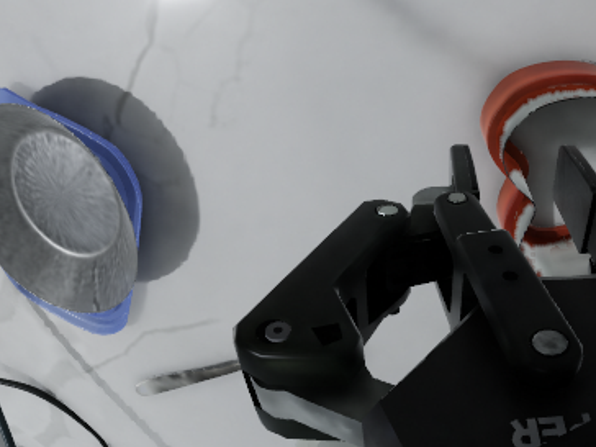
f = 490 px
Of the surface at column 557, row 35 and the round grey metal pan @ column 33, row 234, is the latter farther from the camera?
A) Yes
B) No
A
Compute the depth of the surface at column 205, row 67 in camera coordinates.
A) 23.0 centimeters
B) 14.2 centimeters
A
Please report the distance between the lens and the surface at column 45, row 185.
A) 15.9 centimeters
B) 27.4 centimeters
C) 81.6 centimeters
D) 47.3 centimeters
B
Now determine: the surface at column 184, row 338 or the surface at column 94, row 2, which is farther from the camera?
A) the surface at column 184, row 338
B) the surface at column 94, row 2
A
